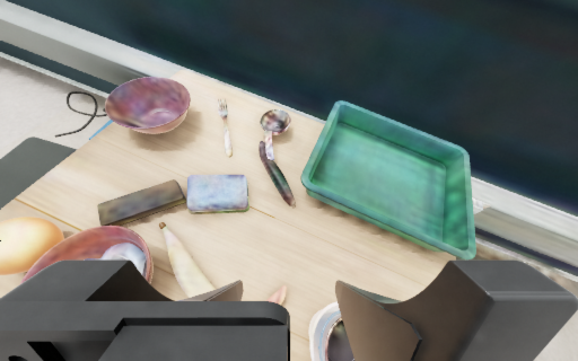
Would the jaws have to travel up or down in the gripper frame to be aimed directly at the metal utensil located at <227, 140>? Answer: up
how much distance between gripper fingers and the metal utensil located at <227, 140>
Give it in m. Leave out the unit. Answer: 0.377
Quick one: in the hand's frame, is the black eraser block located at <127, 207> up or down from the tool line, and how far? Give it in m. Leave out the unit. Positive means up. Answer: -0.039
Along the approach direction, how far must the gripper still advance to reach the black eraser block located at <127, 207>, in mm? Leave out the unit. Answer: 184
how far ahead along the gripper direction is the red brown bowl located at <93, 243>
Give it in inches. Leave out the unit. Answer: 4.9
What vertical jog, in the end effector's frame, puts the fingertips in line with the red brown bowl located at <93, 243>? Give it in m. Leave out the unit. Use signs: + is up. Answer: -0.067
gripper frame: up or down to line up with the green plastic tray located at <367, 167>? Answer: down
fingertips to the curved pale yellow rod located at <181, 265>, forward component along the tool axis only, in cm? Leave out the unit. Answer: 12.2
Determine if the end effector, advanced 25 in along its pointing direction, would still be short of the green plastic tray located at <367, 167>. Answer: No
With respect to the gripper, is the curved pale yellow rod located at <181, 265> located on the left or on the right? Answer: left
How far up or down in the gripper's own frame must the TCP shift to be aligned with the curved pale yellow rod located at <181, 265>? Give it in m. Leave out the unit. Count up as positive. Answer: -0.109
